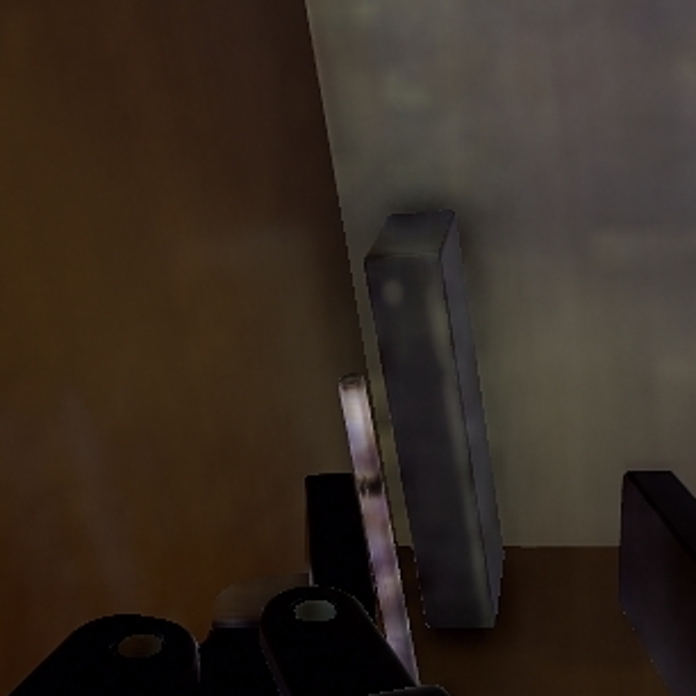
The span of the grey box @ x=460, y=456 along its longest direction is thirteen centimetres.
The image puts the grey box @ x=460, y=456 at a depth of thirty-three centimetres.
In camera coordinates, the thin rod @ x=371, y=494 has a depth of twenty-three centimetres.
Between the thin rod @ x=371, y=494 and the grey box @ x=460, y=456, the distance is eleven centimetres.
